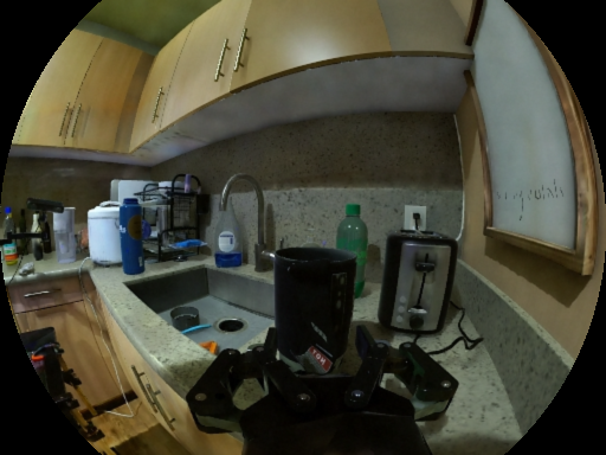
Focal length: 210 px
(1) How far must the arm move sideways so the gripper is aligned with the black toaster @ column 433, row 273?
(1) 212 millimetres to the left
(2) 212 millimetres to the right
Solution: 2
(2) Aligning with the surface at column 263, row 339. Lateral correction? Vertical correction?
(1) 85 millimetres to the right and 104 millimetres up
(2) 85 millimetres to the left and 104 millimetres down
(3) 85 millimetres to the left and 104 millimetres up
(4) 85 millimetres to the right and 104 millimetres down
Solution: 2
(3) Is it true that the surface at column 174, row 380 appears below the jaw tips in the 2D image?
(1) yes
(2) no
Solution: 1
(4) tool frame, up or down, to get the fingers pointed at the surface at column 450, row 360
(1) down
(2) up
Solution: 1
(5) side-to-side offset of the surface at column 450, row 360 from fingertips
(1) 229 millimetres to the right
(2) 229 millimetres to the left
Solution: 1
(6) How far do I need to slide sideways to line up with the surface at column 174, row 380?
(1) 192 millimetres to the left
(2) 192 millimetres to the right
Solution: 1
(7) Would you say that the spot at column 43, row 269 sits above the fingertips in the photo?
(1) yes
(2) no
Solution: 1
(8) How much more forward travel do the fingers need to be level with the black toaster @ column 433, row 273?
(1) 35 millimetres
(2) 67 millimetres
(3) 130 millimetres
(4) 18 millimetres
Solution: 3
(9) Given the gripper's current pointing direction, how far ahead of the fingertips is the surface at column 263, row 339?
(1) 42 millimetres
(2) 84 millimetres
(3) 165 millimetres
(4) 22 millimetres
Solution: 3
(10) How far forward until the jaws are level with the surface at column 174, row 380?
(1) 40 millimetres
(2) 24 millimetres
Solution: 2
